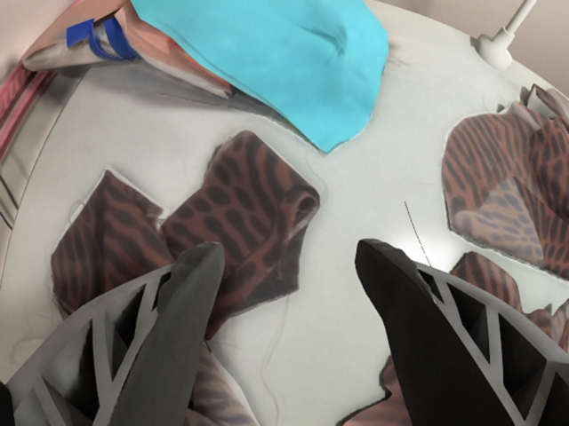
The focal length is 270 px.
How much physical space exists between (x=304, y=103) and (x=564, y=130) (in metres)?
0.23

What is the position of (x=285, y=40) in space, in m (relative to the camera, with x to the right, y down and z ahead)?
(0.001, -0.090, 0.118)

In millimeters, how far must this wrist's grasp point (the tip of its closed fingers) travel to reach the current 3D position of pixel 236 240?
62

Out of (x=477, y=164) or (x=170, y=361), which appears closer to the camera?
(x=170, y=361)

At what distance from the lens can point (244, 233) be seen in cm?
13.2

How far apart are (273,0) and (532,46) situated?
47.4 cm

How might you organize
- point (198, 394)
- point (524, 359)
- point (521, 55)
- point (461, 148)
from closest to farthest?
point (524, 359)
point (198, 394)
point (461, 148)
point (521, 55)

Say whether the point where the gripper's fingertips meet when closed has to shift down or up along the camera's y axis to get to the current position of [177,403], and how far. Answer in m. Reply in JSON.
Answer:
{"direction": "down", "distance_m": 0.021}

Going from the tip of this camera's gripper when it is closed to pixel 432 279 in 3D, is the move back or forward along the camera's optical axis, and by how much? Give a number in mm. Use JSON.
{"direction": "back", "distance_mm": 25}

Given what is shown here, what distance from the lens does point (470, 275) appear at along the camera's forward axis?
12.2cm

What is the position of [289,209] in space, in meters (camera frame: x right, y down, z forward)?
(0.002, -0.002, 0.134)

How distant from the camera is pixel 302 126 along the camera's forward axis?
0.15 metres

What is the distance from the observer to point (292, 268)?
0.419 ft

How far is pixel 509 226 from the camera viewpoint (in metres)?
0.13

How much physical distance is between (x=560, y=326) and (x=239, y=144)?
9.62 inches

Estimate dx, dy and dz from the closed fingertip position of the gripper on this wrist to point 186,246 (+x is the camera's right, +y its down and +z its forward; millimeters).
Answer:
(-54, 2, 56)

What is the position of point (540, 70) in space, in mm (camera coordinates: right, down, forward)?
(471, -262, 272)

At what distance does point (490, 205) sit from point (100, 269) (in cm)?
23.7

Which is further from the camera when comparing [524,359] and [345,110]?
[345,110]

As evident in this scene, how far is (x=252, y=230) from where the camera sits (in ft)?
0.43

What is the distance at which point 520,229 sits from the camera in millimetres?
130

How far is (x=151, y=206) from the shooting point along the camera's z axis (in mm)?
138

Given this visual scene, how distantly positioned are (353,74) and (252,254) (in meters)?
0.12

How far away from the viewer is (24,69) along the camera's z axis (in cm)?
16.8

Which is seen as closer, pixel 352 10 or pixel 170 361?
pixel 170 361

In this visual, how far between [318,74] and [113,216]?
0.14 meters

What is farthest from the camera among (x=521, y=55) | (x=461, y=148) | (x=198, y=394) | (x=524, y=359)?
(x=521, y=55)
